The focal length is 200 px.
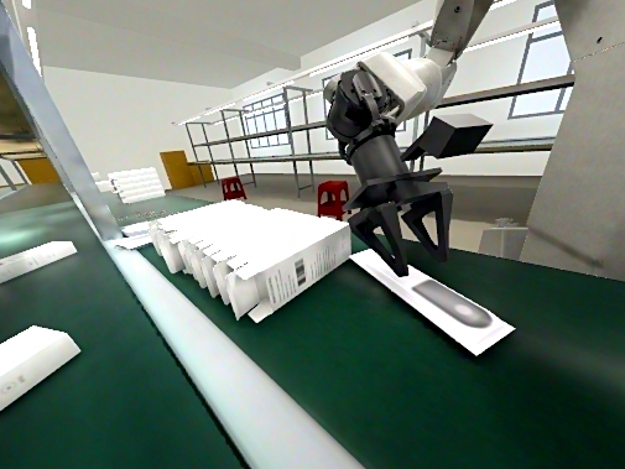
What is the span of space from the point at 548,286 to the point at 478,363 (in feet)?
0.533

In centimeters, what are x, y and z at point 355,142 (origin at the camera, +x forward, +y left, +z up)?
(24.3, -5.2, 11.1)

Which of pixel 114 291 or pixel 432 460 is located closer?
pixel 432 460

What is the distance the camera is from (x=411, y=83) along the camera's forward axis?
290 mm

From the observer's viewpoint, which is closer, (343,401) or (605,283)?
(343,401)

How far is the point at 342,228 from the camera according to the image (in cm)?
30.6

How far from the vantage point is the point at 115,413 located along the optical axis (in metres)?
0.175

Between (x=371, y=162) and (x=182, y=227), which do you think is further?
(x=182, y=227)

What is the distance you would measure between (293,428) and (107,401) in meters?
0.176

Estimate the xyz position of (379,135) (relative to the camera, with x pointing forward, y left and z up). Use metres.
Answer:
(0.236, -0.078, 0.116)

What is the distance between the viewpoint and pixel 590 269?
1.072 feet

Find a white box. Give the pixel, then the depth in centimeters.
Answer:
[224,228], 35.6 centimeters

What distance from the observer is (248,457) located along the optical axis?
5.22 inches

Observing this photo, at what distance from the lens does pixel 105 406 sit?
0.595ft

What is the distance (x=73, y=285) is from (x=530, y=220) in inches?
35.57

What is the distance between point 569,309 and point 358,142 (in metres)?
0.280

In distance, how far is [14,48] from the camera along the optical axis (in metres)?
0.387

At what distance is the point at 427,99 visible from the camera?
1.240 feet
